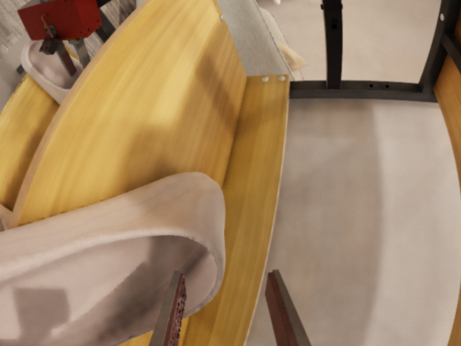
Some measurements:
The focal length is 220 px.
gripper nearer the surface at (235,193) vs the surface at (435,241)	the surface at (235,193)
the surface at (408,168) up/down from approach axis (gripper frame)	up by 2.9 cm
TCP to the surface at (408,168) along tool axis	15.0 cm
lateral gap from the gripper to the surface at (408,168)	right by 29.7 cm
